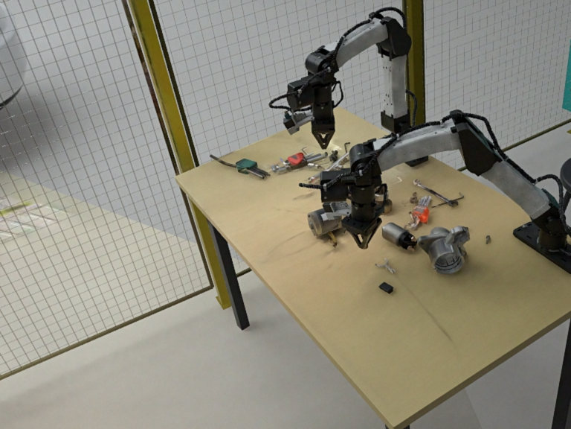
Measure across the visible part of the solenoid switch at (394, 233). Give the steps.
Real size ≈ 10.9 cm
Edge pixels: (381, 227), (415, 245)
Apparent size = √((415 - 381)² + (245 - 227)²) = 38 px
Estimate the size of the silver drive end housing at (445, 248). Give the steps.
Real size ≈ 11.4 cm
Edge pixels: (429, 259), (469, 234)
Apparent size = √((469 - 429)² + (259 - 234)²) = 47 px
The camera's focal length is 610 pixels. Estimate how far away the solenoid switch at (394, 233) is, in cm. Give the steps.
Depth = focal length · real size / apparent size = 610 · 10.9 / 38 = 175.0 cm
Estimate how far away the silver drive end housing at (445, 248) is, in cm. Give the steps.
Depth = focal length · real size / apparent size = 610 · 11.4 / 47 = 148.0 cm
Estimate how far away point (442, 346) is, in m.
1.339
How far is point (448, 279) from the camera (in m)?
1.500
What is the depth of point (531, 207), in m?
1.417
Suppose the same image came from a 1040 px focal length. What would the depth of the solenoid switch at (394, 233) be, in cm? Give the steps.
Depth = focal length · real size / apparent size = 1040 · 10.9 / 38 = 298.3 cm
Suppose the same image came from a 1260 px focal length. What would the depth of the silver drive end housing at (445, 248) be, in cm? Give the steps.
Depth = focal length · real size / apparent size = 1260 · 11.4 / 47 = 305.6 cm
